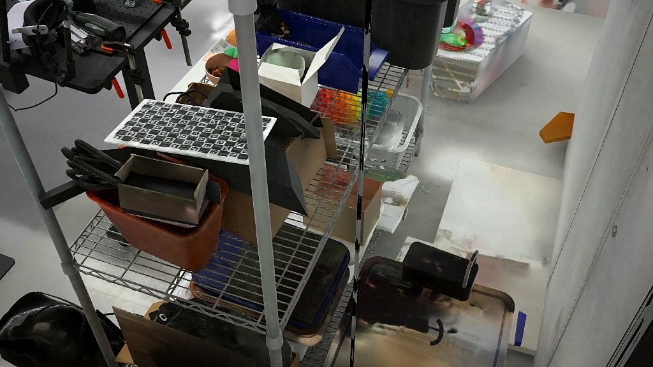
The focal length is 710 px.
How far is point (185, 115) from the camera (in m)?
1.50
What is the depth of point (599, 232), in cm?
159.6
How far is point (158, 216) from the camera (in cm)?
131.9
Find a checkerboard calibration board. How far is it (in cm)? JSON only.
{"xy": [173, 135], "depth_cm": 141.9}
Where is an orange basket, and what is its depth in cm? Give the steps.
Position in the image: (152, 216)
Endpoints: (67, 164), (219, 229)
Size in pixels = sqrt((219 - 67)^2 + (229 - 164)^2) = 165 px
Physical size: about 33.3 cm
Depth = focal length * physical size / size in pixels = 710 * 33.3 / 165 = 143.3 cm
